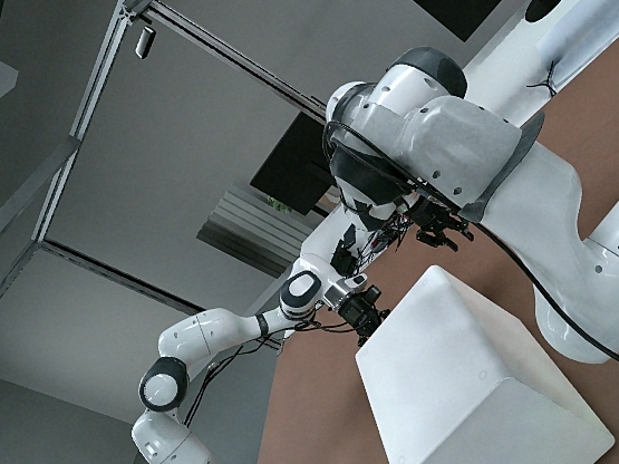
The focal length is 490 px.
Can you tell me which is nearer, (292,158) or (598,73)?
(598,73)

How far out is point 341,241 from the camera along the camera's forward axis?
2347 mm

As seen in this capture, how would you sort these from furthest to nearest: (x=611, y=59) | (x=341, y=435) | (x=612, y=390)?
(x=341, y=435) → (x=611, y=59) → (x=612, y=390)

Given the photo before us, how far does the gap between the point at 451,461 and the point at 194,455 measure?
0.645m

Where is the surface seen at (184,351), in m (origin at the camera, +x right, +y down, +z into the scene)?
(-0.299, 0.289, 1.199)

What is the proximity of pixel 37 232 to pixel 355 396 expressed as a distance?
1392mm

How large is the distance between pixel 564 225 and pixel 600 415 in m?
0.544

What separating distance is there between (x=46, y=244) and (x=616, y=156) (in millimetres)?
2021

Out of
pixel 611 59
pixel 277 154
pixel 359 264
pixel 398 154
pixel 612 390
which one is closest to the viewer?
pixel 398 154

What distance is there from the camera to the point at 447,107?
0.525 metres

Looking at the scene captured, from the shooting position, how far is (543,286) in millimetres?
544

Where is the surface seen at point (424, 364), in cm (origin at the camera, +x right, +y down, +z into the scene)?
(21.0, 24.1, 87.9)

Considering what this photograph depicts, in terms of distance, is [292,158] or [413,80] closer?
[413,80]

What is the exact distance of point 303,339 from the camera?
2195mm

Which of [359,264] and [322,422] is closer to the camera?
[322,422]

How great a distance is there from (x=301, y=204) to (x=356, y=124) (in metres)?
2.021

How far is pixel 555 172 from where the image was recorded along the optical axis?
507mm

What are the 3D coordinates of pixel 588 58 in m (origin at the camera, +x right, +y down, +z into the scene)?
(0.811, -0.504, 1.386)

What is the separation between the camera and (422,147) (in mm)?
535

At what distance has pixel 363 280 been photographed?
1.323 m

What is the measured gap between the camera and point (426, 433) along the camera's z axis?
30.96 inches

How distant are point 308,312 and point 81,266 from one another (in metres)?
1.229

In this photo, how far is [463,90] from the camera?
0.621 meters
